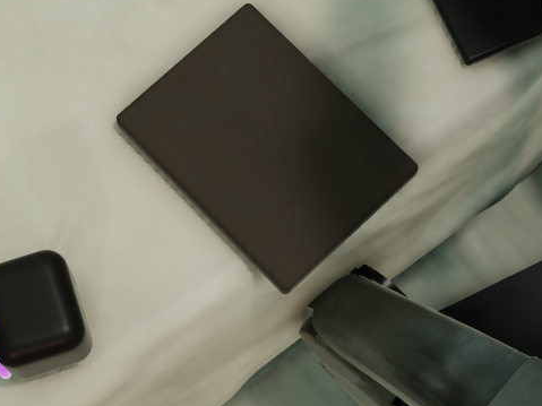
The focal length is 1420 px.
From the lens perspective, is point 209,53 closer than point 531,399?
No

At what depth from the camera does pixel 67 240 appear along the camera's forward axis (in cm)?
112.6

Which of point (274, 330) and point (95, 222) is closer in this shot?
point (95, 222)

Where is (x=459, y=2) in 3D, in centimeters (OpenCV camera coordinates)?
(15.7, -16.6, 117.8)

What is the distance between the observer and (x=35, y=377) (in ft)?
3.587

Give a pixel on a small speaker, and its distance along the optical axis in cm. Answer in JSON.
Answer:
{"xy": [26, 311], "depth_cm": 102.8}

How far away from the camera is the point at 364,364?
119.1 cm

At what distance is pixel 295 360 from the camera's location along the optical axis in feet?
5.104

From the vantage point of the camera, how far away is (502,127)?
1215 millimetres

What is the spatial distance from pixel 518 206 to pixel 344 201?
1.777 ft

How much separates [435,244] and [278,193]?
317 mm

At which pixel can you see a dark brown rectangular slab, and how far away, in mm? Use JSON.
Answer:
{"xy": [246, 157], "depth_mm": 1127}

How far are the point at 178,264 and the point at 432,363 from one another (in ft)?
0.712

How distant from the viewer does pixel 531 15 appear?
117.6cm

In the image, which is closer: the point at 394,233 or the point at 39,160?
the point at 39,160

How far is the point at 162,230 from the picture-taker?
113.0 centimetres

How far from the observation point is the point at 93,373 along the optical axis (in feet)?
3.599

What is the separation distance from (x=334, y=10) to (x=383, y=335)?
27.4cm

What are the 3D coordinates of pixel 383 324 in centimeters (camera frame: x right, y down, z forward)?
(9.3, 10.0, 117.7)
